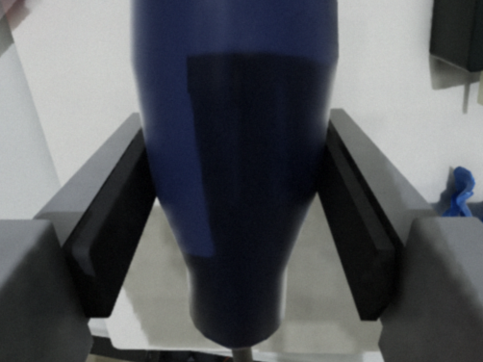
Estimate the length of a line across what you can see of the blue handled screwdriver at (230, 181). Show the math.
Real size: about 2.9 cm
Edge pixels: (152, 181), (319, 181)
Apparent size = 319 - 152 = 167 px
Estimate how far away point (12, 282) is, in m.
0.033
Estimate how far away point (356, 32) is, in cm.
12.1
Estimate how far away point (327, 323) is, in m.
0.192
